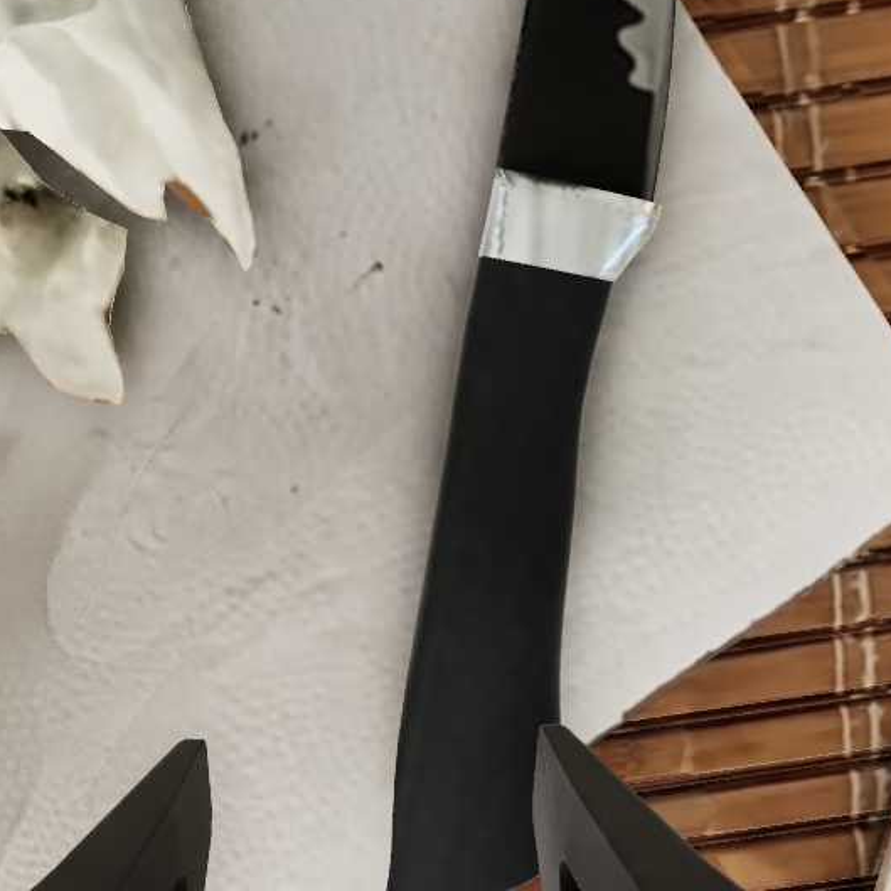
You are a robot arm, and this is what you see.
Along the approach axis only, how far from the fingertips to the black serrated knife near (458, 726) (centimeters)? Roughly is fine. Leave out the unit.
2
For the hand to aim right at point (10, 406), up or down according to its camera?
up
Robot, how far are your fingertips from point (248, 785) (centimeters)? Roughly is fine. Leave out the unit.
4
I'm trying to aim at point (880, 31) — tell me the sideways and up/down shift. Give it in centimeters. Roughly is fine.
7 right and 9 up
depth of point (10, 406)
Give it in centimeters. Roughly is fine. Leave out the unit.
13
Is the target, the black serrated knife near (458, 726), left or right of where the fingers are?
right
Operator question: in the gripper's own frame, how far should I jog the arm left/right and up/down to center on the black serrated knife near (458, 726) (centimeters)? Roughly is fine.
1 right and 1 down
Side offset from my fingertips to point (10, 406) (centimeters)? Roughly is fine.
5 left
